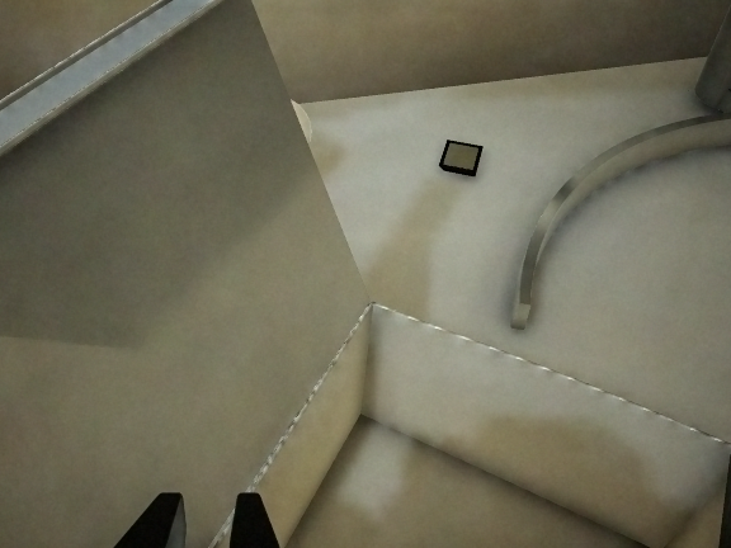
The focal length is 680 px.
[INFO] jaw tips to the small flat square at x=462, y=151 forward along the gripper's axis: 33.9 cm.
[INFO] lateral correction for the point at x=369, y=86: 6.6 cm to the right.
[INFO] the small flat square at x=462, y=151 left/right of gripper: Right.
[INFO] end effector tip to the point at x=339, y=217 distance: 29.2 cm.
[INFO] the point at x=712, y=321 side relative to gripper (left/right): Right.
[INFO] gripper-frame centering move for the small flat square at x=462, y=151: 11.9 cm to the right; 3.1 cm down.
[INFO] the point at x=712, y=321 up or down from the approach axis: Down.
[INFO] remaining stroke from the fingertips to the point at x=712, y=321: 20.7 cm.
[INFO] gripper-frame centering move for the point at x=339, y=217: 3.7 cm to the right; 5.5 cm down.
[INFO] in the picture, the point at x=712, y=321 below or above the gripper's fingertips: Above.
